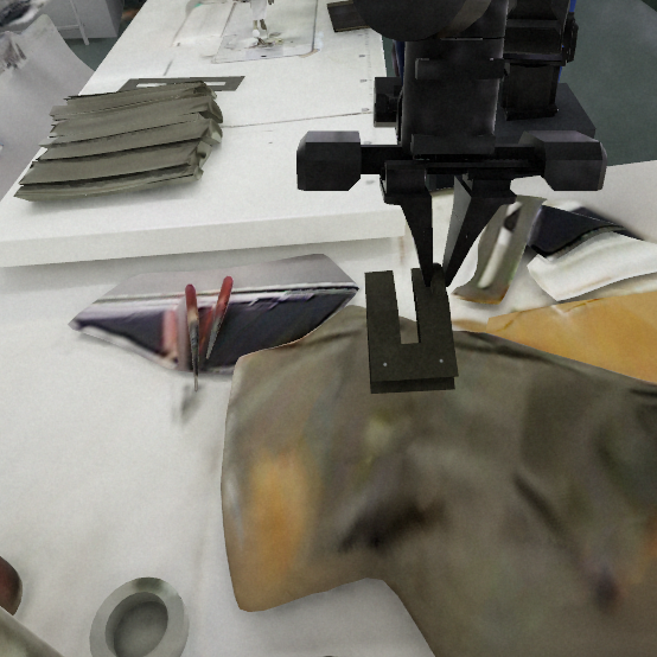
Query: Check which of the olive slotted strip at <384, 352> and the white folded sheet at <555, 279> is farther from the camera.
Result: the white folded sheet
Query: What's the distance to the tape roll at <142, 645> from the camera position? Round it.
Result: 0.42 meters
Query: is point <452, 10> further away than 0.15 meters from cam
Answer yes or no.
Result: yes
Query: Does the camera see point <136, 279> at a greater distance than point <346, 167>? Answer yes or no.
Result: yes
Query: How far would I have to move to get from the olive slotted strip at <384, 352> to the white folded sheet at <555, 279> in a straight line? Round it.
Result: 0.30 meters
Query: Estimate the camera's range to point <23, 656>. Round it.
Result: 0.31 meters
